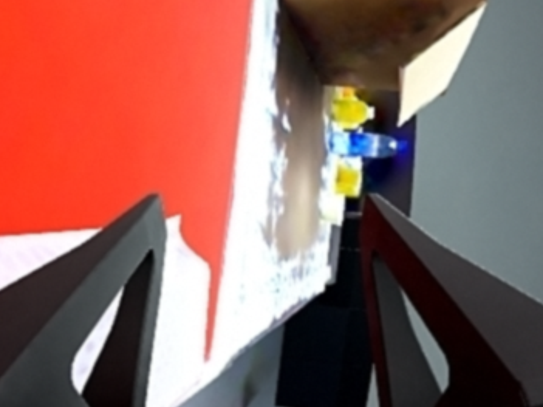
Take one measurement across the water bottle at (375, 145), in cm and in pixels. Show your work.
Actual size ≈ 20.2 cm
Edge pixels: (329, 142), (404, 147)
Size in pixels = √((404 - 329)² + (147 - 142)²) = 75 px
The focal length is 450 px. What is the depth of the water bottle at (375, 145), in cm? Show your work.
Distance = focal length × actual size / size in pixels = 450 × 20.2 / 75 = 121.2 cm
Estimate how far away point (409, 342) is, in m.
0.10
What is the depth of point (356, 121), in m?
1.19
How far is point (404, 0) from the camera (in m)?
0.54
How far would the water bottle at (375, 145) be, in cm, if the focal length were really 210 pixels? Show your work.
Distance = focal length × actual size / size in pixels = 210 × 20.2 / 75 = 56.6 cm
